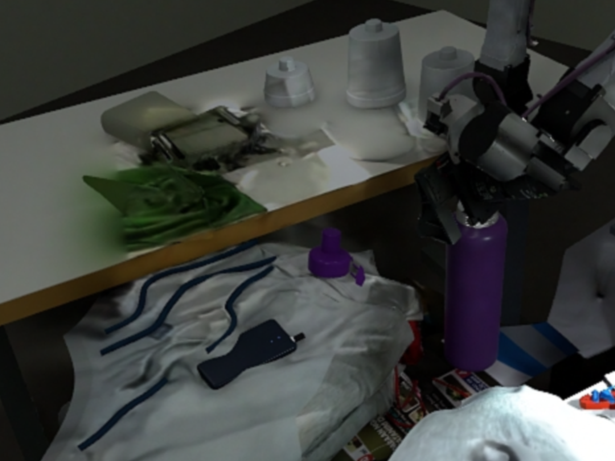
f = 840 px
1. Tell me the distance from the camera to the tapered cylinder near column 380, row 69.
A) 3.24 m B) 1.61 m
B)
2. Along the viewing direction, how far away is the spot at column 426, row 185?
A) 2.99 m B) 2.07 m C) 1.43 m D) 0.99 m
D)
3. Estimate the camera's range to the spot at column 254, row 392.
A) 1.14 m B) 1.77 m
A)
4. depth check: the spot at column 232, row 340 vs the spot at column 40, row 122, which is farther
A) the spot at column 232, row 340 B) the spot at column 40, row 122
B)
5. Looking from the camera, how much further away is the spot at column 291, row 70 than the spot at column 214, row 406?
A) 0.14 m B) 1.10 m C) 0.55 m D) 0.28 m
C)
